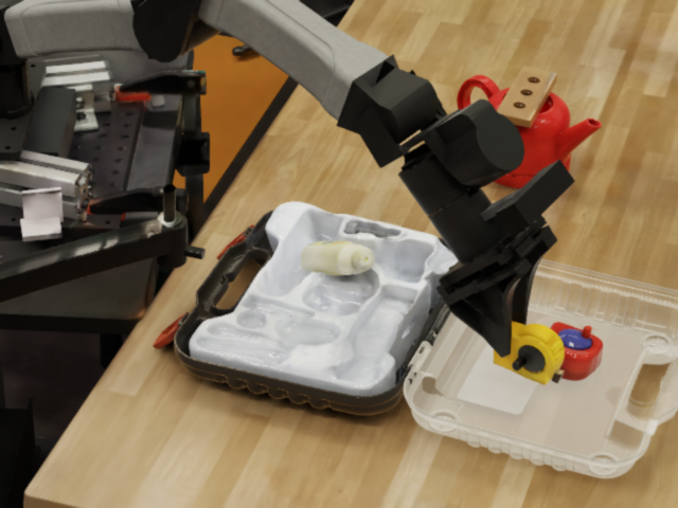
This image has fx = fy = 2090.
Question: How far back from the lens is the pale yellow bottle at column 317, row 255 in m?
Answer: 2.11 m

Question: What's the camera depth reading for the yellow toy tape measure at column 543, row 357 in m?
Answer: 1.98 m

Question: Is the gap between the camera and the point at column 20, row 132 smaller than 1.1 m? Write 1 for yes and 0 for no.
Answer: 0

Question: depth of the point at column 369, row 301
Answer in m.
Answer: 2.07 m

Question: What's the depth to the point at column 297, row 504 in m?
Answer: 1.89 m

